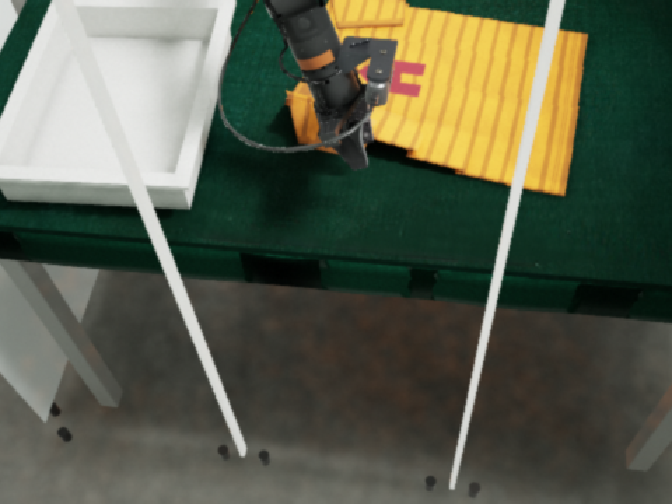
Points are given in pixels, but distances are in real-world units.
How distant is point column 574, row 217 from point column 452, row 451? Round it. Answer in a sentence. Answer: The Euclidean distance from point column 452, row 451 to point column 574, row 217 measures 0.8 meters.
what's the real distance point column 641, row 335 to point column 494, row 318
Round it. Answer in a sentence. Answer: The straight-line distance between point column 641, row 335 and point column 494, row 318 is 0.3 meters.
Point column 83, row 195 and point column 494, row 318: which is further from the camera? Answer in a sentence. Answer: Out of point column 83, row 195 and point column 494, row 318, the one further from the camera is point column 494, row 318.
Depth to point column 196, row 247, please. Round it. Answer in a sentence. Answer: Relative to the camera, point column 196, row 247 sits at a depth of 1.1 meters.
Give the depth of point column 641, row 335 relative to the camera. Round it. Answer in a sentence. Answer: Point column 641, row 335 appears at a camera distance of 1.8 meters.
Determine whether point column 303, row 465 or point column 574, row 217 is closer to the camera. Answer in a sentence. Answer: Comparing how far point column 303, row 465 and point column 574, row 217 are from the camera, the nearer is point column 574, row 217.
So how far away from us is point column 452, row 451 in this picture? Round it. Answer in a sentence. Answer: The photo places point column 452, row 451 at a depth of 1.7 meters.
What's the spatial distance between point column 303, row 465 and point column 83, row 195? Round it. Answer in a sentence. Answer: From point column 303, row 465 to point column 83, row 195 it is 0.8 meters.
